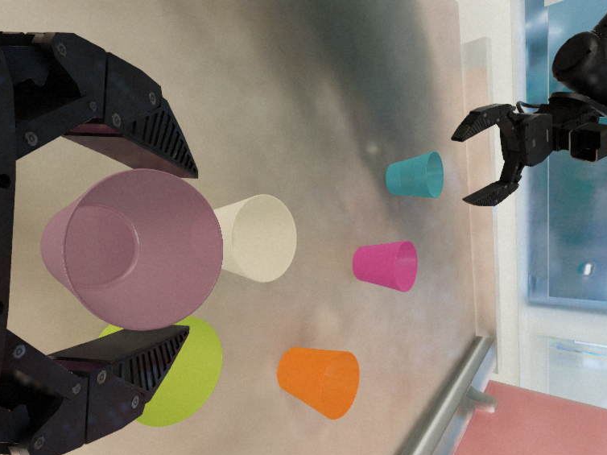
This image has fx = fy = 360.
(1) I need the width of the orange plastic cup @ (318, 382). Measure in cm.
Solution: 7.2 cm.
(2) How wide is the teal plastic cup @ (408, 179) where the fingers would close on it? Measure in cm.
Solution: 6.7 cm.
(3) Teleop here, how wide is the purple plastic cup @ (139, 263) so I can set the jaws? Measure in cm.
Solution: 8.7 cm.
